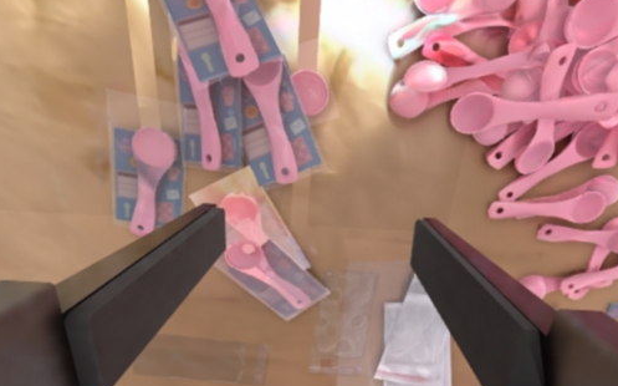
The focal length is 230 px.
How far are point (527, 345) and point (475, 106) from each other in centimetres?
23.6

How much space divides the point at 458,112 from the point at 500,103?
0.03 m

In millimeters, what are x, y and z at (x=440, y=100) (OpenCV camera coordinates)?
(126, -88, 201)

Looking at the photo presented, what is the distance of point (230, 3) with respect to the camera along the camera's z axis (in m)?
0.16

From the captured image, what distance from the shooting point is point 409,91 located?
0.631 ft

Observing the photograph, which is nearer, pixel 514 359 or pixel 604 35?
pixel 514 359

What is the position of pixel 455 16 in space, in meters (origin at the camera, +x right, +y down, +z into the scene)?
(0.126, -0.150, 0.176)

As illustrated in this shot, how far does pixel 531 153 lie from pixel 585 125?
0.05m

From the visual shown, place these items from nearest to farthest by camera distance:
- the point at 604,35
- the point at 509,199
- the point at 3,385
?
the point at 3,385
the point at 604,35
the point at 509,199

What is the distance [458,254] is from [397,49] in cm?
20.6

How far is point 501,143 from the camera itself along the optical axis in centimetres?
20.5

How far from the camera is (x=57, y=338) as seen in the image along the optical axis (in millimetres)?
34

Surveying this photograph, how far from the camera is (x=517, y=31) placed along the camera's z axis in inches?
6.71

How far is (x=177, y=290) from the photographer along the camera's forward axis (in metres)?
0.05

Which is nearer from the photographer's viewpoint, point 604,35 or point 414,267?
point 414,267

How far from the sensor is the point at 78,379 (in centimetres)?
3.8

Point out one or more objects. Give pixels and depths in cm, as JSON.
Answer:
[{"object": "clear plastic bag", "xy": [340, 321], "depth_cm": 28.5}]

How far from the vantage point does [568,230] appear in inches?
9.03
